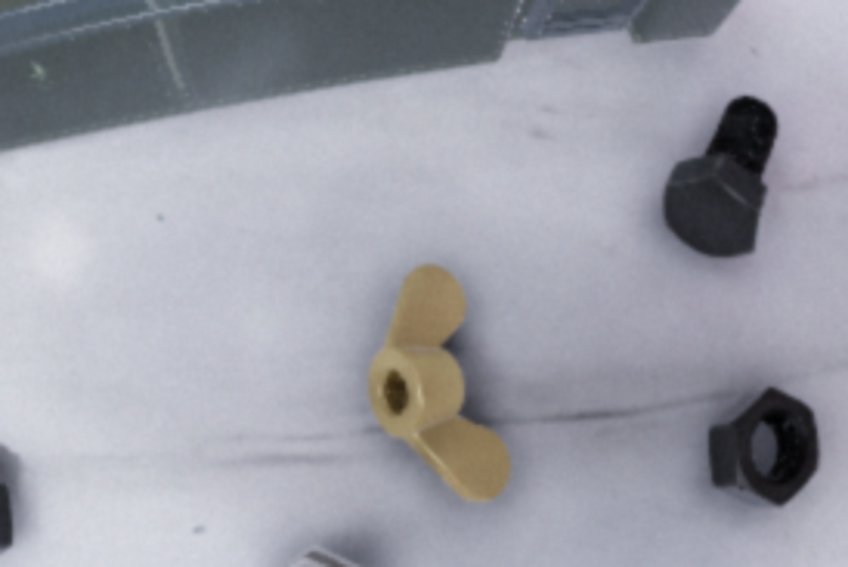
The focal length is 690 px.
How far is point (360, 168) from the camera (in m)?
0.158
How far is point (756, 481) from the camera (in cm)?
11.7
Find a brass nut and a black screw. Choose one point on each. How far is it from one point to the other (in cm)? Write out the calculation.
Brass nut: pixel (410, 385), depth ~ 12.2 cm
Black screw: pixel (744, 137), depth ~ 14.2 cm
Difference in the image plane ~ 9.6 cm
Depth difference = 14.2 - 12.2 = 2.0 cm
Distance = sqrt(difference in the image plane**2 + depth difference**2) = sqrt(9.6**2 + 2.0**2) = 9.8 cm
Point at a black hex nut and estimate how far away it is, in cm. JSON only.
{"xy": [735, 460], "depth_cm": 12.0}
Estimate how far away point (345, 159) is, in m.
0.159
